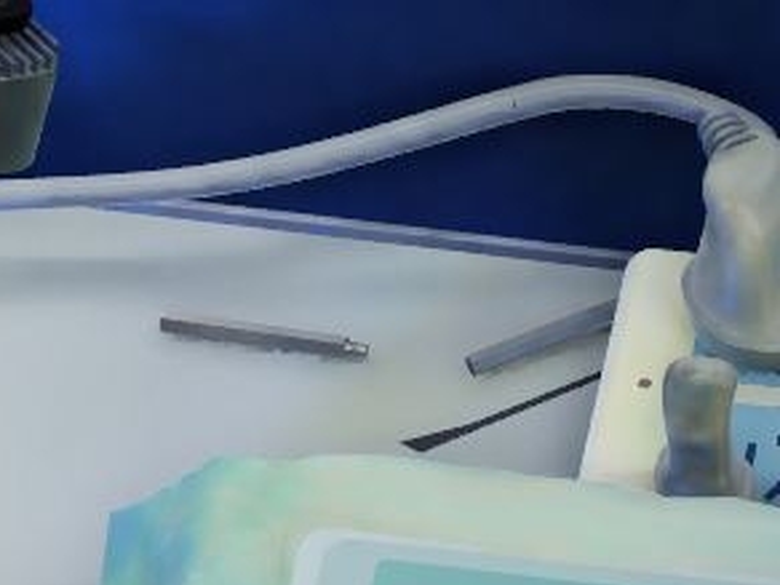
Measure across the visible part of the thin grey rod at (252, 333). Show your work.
Physical size ~ 5.1 cm
Opposite edges: (160, 320), (368, 350)
Size in pixels = sqrt((368 - 160)**2 + (350 - 320)**2) = 210 px
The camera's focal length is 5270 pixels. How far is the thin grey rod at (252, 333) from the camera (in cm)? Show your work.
Distance = focal length * physical size / size in pixels = 5270 * 5.1 / 210 = 128.0 cm
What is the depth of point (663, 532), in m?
1.120
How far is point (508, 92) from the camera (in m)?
1.225
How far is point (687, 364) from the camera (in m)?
1.124
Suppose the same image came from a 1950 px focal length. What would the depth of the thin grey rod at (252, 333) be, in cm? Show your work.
Distance = focal length * physical size / size in pixels = 1950 * 5.1 / 210 = 47.4 cm
